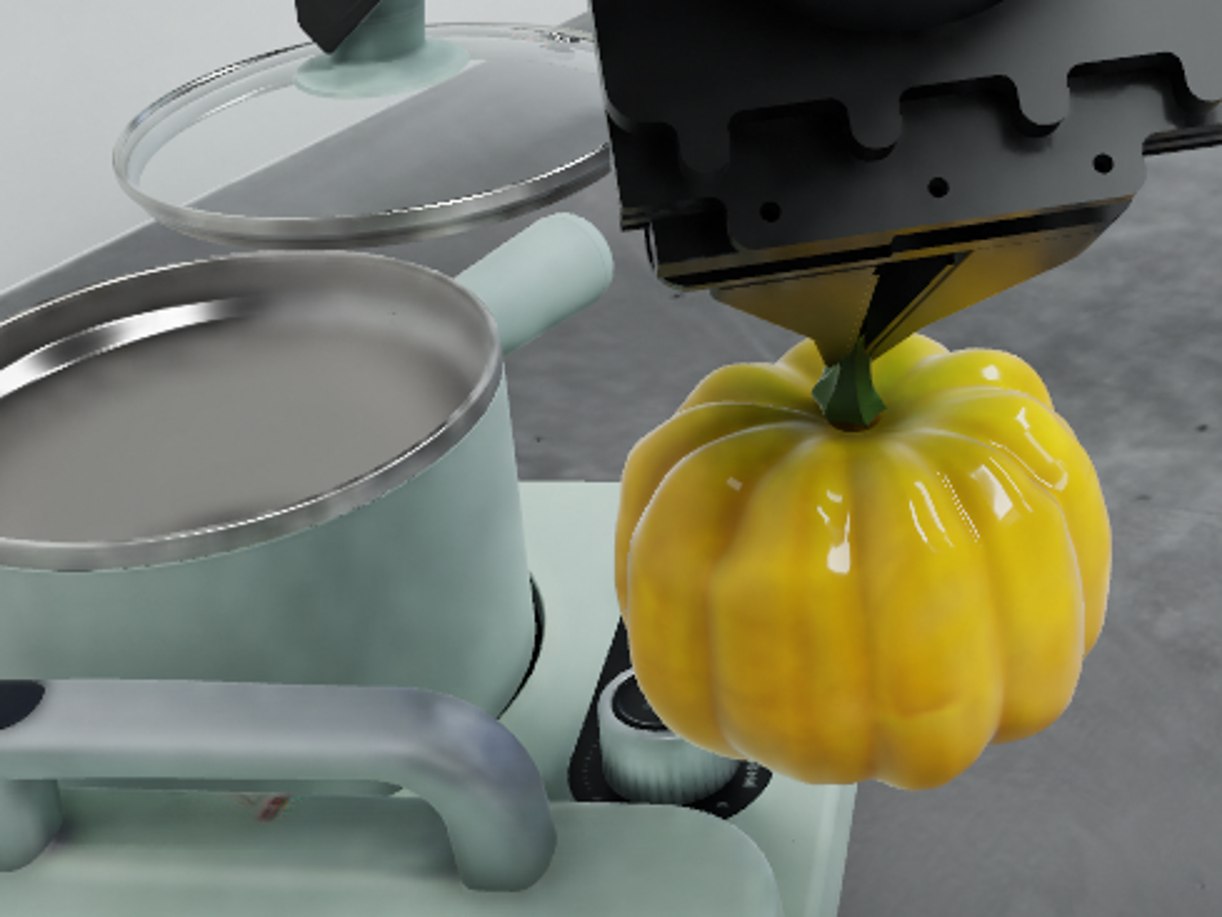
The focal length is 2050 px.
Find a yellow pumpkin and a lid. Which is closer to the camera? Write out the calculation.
Yellow pumpkin: pixel (883, 508), depth ≈ 30.5 cm
Lid: pixel (393, 131), depth ≈ 55.2 cm
Compare the depths: 30.5 < 55.2
Answer: yellow pumpkin
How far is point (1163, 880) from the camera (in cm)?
54.1
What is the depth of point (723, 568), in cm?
31.1
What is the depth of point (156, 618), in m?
0.467
